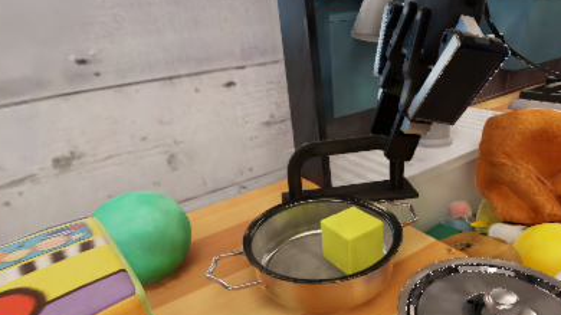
1. Is the small steel pan at pixel column 294, row 262 in excess of 400 mm from the lens? Answer yes or no.
No.
2. Between the spot at column 458, row 20 and the spot at column 38, row 232, which is at greater depth?
The spot at column 458, row 20.
3. What's the camera's distance to the orange towel at pixel column 517, row 148?
341 mm.
4. How far off is the spot at column 419, row 13 from whoever took this picture?
234 mm.
5. Which lies at the greater depth: the spot at column 312, row 292 or the spot at column 144, row 133?
The spot at column 144, row 133.
6. Find the real distance, not the image one, between the small steel pan at pixel column 294, row 262 and the orange towel at pixel column 517, row 148.
256 mm.
7. So how far away from us is the spot at column 508, row 203 in this picture?
337 mm.
8. Please tell me the depth of the spot at column 46, row 33 as seen from the camera.
258 mm.
